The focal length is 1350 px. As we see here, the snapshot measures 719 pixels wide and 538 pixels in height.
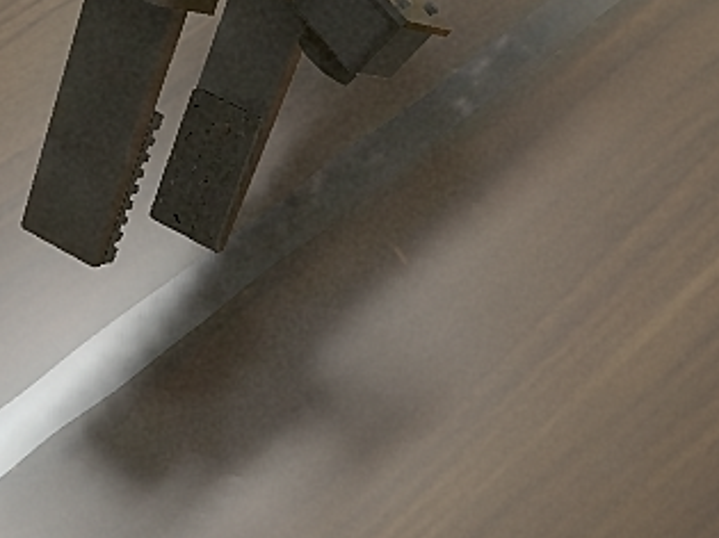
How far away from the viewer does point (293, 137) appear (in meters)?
0.439

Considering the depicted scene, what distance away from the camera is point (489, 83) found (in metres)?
0.463

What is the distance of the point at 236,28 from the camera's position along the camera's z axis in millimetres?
357

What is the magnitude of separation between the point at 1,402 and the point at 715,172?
9.61 inches

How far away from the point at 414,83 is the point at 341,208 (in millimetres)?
58

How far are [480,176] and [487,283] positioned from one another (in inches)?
1.56

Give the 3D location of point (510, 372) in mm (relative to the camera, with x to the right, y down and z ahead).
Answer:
(45, 31, 410)

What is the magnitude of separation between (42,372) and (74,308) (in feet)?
0.074

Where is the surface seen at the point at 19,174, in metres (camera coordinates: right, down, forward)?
(-0.106, -0.030, 0.416)

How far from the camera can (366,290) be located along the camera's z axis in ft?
1.363

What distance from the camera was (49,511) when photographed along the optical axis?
0.366 m

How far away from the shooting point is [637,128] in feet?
1.518

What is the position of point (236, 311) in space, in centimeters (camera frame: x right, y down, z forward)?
(-3.7, 1.3, 40.5)

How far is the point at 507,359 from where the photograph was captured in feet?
1.351

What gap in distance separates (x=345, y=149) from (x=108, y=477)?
13.5 cm

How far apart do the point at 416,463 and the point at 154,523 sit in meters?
0.077

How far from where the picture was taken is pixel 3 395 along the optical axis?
380 millimetres

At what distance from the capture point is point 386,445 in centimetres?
39.1
